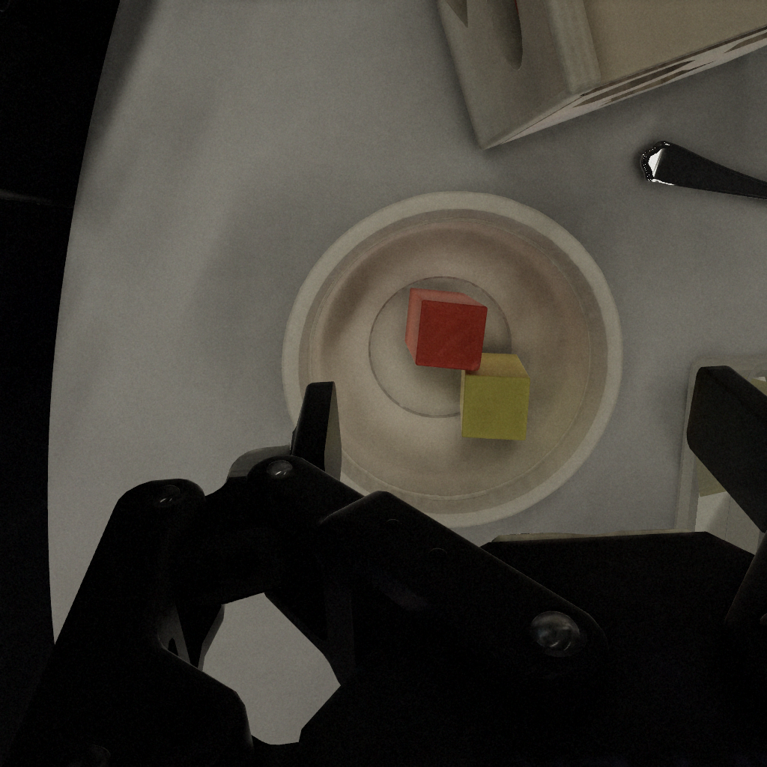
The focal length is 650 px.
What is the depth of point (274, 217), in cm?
33.2
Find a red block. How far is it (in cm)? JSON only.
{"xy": [434, 314], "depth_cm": 27.9}
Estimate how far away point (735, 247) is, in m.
0.345
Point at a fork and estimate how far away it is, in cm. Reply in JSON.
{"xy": [700, 174], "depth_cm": 33.3}
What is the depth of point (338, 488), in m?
0.106
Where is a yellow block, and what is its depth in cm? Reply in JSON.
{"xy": [506, 401], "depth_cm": 28.7}
